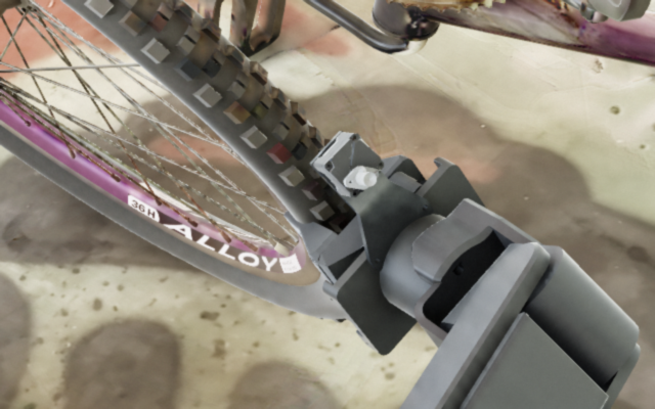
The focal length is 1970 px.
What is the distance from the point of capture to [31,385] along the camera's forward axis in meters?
1.479

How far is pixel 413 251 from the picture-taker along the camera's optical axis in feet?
3.481

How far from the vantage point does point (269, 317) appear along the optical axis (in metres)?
1.516

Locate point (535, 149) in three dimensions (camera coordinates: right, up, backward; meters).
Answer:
(0.173, 0.045, -1.635)

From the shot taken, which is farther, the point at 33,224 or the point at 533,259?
the point at 33,224

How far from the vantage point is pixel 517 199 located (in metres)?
1.594

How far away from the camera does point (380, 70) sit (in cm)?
172.0

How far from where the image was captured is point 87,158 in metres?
1.549

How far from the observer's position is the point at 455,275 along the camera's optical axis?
1.051 metres

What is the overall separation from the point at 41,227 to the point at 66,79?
0.186 m

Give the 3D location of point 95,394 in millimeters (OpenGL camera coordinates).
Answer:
(-173, -142, -1470)

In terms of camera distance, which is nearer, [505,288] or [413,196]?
[505,288]

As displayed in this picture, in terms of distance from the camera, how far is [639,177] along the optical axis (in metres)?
1.604

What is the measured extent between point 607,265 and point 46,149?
452 millimetres

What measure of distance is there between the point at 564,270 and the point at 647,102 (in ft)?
2.389

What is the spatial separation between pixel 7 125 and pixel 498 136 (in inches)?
16.00

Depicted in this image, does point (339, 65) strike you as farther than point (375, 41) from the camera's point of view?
Yes
